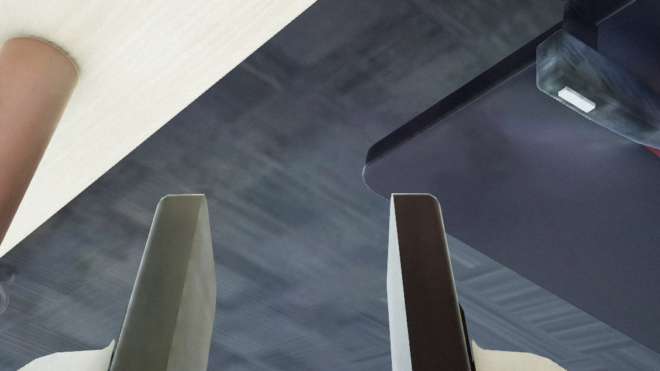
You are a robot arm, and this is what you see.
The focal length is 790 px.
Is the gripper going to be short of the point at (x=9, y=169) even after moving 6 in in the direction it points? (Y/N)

Y

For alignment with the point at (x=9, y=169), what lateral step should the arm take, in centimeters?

16.6 cm left

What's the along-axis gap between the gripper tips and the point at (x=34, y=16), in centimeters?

About 32.4 cm

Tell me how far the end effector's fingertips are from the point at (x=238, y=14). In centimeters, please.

About 31.1 cm

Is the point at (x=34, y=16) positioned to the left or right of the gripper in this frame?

Left

